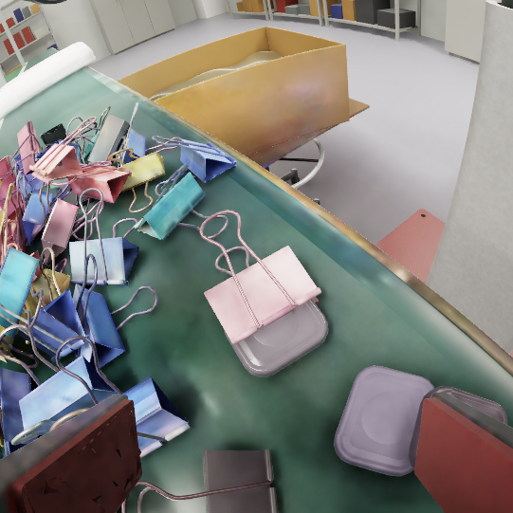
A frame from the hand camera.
sideways offset of the pink binder clip located at 250,295 from fingertips ... 1.3cm to the left
finger-to-pink clip located at 61,210 gap ... 27.8cm
planar end effector move to the blue clip located at 30,218 ... 22.8cm to the left and 9.8cm up
gripper line to the pink binder clip located at 250,295, vertical (wrist cam) ... 3.3cm up
gripper tip distance to the blue binder clip located at 147,399 ... 8.8cm
wrist image vertical delta from the gripper axis to the spot at 189,491 ... 6.1cm down
the pink binder clip located at 250,295 forward offset from fingertips along the tool axis ... 9.9cm
the spot at 402,494 separation from fingertips ... 9.3cm
